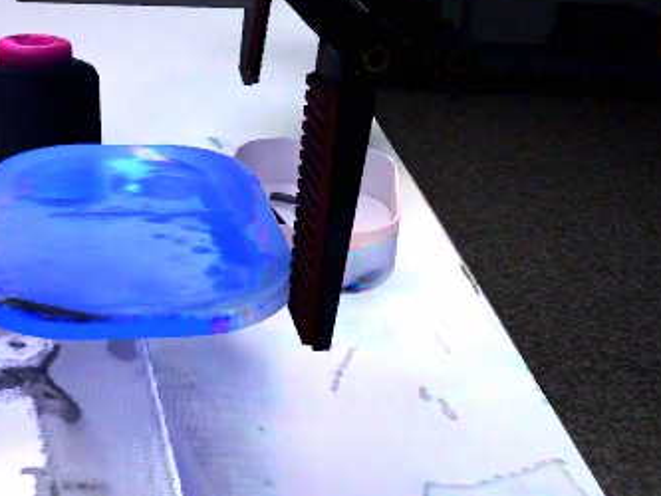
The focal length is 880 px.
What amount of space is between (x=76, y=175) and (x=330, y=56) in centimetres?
13.4

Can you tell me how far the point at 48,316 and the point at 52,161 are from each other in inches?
4.59

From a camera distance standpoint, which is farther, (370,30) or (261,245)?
(261,245)

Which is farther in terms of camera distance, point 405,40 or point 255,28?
point 255,28

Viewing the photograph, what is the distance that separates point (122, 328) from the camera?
223 mm

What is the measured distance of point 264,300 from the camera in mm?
239

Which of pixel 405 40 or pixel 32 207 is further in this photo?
pixel 32 207

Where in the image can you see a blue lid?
[151,237]

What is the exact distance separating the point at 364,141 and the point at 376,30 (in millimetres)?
28

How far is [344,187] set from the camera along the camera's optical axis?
21.7 cm

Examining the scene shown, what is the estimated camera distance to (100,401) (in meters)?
0.26

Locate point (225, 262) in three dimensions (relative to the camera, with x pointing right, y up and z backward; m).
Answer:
(-0.031, -0.004, -0.259)

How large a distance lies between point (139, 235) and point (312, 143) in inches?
3.07

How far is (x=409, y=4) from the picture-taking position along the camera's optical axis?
7.70 inches

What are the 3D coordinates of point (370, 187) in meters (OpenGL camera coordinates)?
(0.023, 0.036, -0.530)

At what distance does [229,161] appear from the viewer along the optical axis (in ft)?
1.09

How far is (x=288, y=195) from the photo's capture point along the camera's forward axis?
0.52m

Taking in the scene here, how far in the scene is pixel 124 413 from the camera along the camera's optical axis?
25.2 cm
